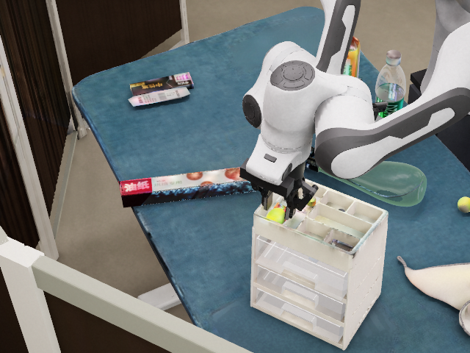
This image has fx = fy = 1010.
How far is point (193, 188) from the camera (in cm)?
219.2
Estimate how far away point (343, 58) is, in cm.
194.3
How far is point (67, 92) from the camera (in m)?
3.27
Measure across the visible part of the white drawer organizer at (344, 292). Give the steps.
Actual size ≈ 28.7 cm
Edges: (289, 324), (341, 192)
Apparent size = √((341 - 289)² + (324 - 192)²) = 142 px
